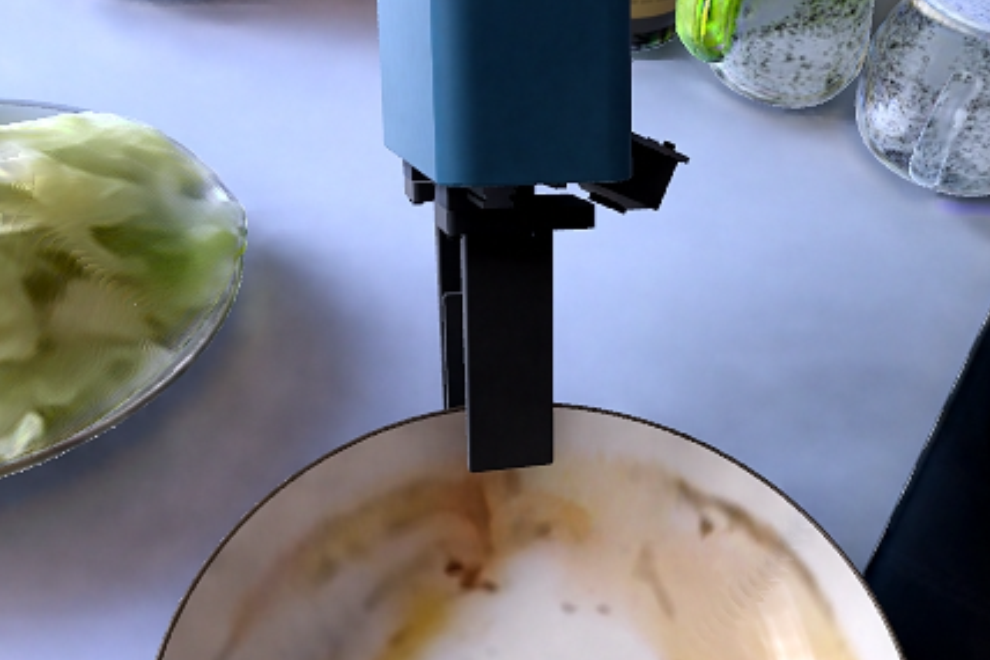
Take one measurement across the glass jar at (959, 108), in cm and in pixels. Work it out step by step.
True span ≈ 7.0 cm
Endpoints: (933, 189), (984, 35)
Span in pixels = √((984 - 933)² + (189 - 35)²) = 162 px
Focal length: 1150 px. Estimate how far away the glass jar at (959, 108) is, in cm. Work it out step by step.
Distance = focal length × true span / span in pixels = 1150 × 7.0 / 162 = 49.7 cm
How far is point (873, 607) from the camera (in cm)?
31.2
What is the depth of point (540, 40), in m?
0.26
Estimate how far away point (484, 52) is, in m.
0.25
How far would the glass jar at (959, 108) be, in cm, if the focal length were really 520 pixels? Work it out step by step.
Distance = focal length × true span / span in pixels = 520 × 7.0 / 162 = 22.5 cm
